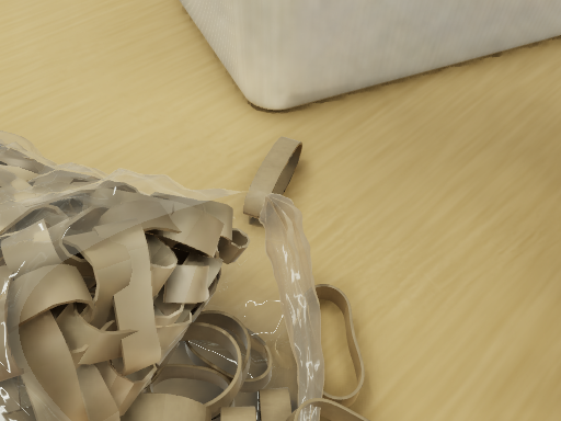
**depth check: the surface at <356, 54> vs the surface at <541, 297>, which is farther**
the surface at <356, 54>

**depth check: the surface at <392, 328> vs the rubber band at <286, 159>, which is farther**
the rubber band at <286, 159>

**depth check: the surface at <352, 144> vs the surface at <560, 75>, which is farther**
the surface at <560, 75>

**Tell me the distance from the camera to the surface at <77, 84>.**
~14.0 inches

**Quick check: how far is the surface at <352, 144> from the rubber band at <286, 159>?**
~2.5 inches

